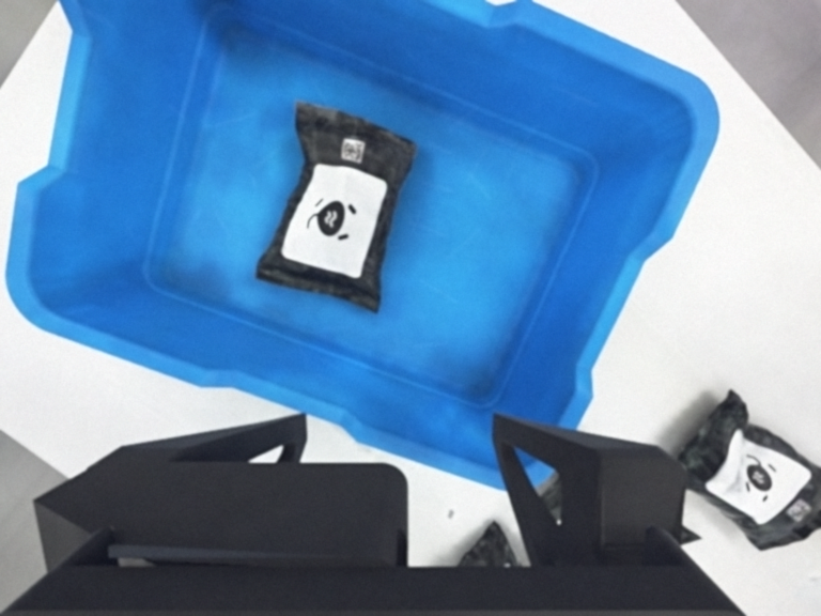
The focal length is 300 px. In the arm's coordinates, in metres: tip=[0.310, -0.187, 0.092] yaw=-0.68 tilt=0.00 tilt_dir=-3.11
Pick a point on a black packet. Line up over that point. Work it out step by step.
Black packet: at (325, 204)
Spot straight below the gripper: (404, 359)
Offset right in the picture ≈ -0.051 m
Offset up in the picture ≈ 0.113 m
Picture right, in the arm's axes = (cos(yaw), sin(yaw)) = (cos(-0.68), sin(-0.68)) = (0.778, -0.629)
Picture up, in the arm's axes = (-sin(yaw), cos(yaw)) = (0.629, 0.778)
Move = offset right × picture right + offset up × picture up = -0.051 × (0.778, -0.629) + 0.113 × (0.629, 0.778) = (0.031, 0.120) m
Target = tip + move = (0.310, -0.187) + (0.031, 0.120) = (0.341, -0.067) m
Length of the move = √(0.031² + 0.120²) = 0.124 m
Lined up to begin with (within 0.02 m)? 0.124 ≥ 0.02, so no
